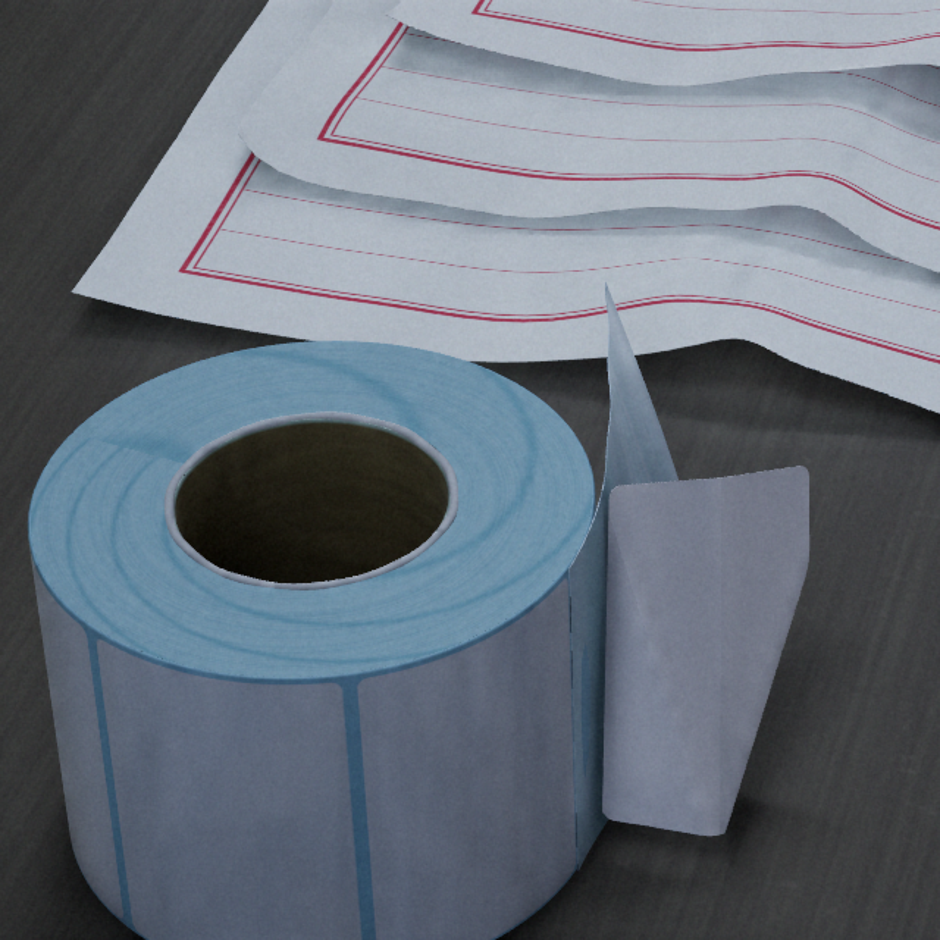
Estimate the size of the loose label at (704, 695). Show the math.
True span ≈ 5.7 cm
Edge pixels: (702, 835), (709, 478)
Span in pixels = √((709 - 702)² + (835 - 478)²) = 357 px
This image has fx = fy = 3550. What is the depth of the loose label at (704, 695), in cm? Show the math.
Depth = focal length × true span / span in pixels = 3550 × 5.7 / 357 = 56.7 cm
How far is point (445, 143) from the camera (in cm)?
73.4
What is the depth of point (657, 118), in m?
0.74
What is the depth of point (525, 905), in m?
0.55
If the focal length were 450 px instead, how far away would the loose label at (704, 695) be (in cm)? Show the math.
Depth = focal length × true span / span in pixels = 450 × 5.7 / 357 = 7.2 cm
